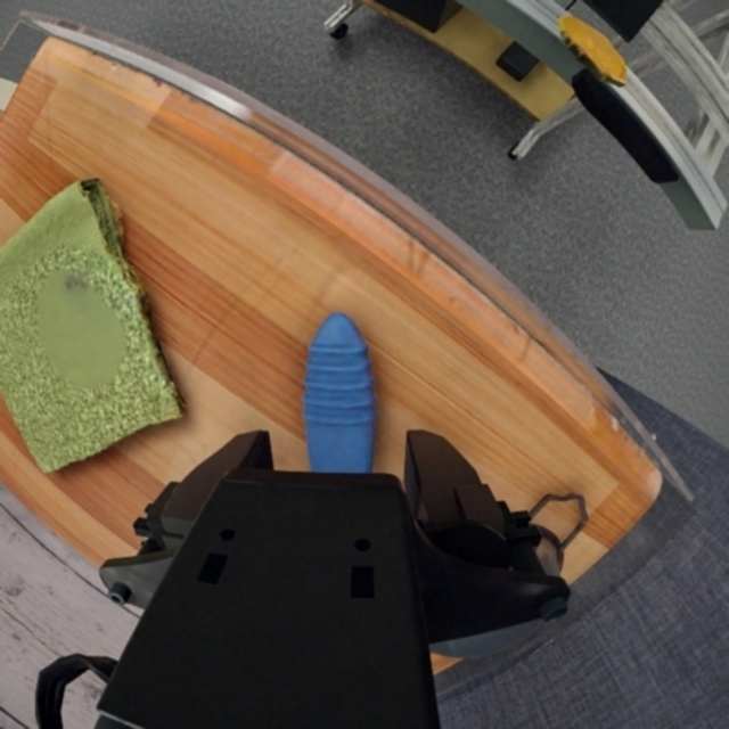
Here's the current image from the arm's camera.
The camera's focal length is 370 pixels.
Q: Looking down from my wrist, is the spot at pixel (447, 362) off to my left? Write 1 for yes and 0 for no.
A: 0
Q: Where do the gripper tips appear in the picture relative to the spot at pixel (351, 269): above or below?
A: Below.
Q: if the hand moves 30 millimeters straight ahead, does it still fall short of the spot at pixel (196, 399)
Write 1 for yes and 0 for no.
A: 0
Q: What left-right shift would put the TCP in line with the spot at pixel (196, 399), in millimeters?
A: Left by 55 millimeters.
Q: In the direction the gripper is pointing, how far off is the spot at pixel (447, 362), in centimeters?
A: About 1.1 centimeters.
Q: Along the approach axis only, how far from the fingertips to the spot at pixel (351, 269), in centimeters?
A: About 1.1 centimeters.
